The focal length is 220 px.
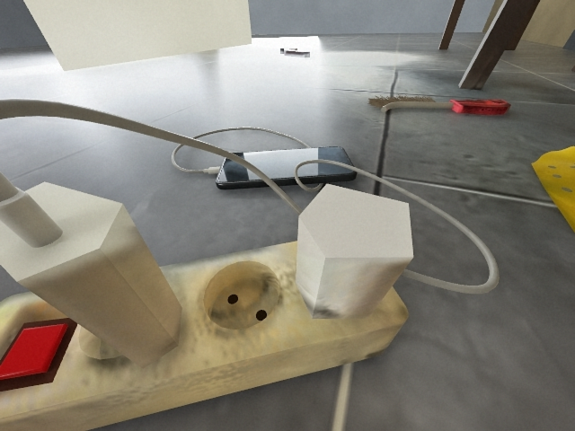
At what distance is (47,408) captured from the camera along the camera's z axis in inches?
3.11

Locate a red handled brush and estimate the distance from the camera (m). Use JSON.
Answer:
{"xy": [492, 104], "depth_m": 0.427}

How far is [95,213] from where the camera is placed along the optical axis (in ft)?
0.19

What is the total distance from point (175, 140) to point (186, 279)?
0.225ft

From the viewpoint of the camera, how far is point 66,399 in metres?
0.08

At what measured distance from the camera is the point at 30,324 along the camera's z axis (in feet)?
0.33

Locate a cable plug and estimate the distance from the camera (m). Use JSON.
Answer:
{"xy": [13, 199], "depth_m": 0.044}

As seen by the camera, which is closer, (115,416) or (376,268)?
(376,268)

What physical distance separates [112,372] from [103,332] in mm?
38

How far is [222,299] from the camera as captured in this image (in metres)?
0.12

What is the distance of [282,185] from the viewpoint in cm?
24.9

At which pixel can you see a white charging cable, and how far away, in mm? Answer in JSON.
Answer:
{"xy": [90, 116], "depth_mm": 63}

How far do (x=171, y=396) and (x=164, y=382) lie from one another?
0.02 meters

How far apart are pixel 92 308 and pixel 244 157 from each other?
25.4 cm

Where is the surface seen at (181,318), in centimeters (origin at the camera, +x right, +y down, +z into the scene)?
(-4.8, 4.6, 10.1)

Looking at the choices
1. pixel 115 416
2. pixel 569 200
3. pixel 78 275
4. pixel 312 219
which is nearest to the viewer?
pixel 78 275

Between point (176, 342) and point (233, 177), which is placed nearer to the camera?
point (176, 342)

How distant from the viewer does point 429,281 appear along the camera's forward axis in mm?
112

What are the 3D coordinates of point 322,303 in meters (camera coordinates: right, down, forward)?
(0.013, 0.034, 0.087)

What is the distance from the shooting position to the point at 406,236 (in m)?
0.07

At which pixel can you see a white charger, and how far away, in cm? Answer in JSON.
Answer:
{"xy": [346, 234], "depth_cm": 7.0}
